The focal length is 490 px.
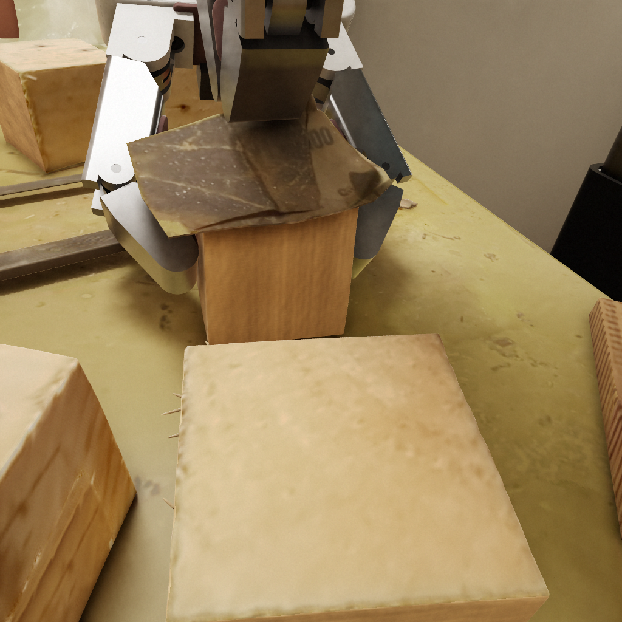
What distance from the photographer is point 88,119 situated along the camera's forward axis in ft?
1.282

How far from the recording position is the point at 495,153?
1285 mm

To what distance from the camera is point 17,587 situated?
11.8 cm

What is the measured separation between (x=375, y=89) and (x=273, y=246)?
935mm

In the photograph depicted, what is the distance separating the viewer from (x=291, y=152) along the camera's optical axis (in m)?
0.231

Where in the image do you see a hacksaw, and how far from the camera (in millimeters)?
[109, 246], 291 millimeters

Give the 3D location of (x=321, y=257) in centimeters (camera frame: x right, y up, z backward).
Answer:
(0.5, 2.6, -23.4)

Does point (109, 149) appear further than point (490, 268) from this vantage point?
No

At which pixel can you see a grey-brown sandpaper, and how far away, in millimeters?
(266, 158), 227 millimeters

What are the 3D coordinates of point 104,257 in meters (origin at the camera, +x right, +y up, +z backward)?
(-0.131, 0.034, -0.307)

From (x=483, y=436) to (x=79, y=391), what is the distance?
0.561ft

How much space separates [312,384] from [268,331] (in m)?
0.120

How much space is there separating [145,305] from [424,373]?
0.184 m

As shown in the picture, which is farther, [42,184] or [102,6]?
[42,184]

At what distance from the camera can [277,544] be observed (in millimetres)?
100

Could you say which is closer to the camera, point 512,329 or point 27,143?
point 512,329

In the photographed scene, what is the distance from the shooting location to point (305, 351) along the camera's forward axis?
0.146 meters

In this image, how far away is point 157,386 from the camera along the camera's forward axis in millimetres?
230

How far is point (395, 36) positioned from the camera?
979 mm
